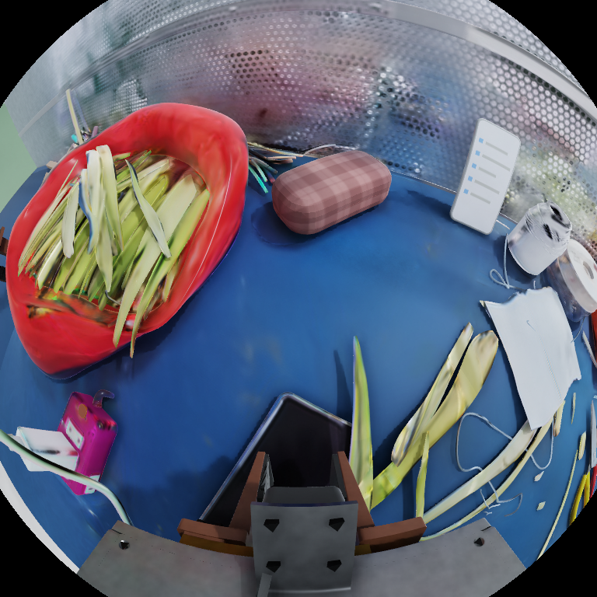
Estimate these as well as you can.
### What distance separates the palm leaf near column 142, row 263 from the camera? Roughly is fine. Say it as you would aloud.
Nineteen centimetres.

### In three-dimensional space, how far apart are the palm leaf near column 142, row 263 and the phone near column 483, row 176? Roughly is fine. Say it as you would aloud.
Forty centimetres.

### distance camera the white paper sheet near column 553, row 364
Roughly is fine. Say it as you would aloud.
Seventeen centimetres.

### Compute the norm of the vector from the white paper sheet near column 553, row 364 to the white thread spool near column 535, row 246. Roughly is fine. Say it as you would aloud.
Fifteen centimetres.

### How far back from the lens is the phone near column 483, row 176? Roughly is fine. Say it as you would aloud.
Twenty-two centimetres.

